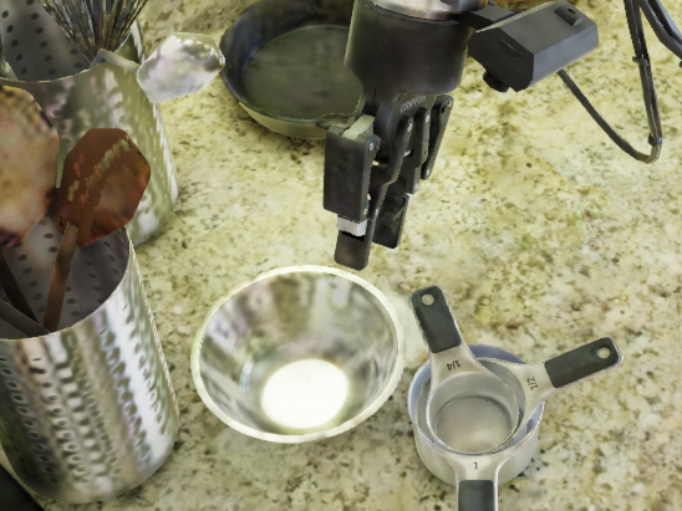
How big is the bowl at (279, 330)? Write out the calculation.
Physical size: about 13.9 cm
Edge pixels: (190, 354), (405, 354)
Size in the image = 405 - 190 = 215 px
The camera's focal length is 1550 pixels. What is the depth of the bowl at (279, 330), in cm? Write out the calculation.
Distance from the camera = focal length * physical size / size in the image = 1550 * 13.9 / 215 = 100.2 cm
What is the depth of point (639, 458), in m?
1.006
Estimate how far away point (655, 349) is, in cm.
105.9
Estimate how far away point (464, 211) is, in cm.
114.2
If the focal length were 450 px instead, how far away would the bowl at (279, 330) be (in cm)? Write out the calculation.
Distance from the camera = focal length * physical size / size in the image = 450 * 13.9 / 215 = 29.1 cm
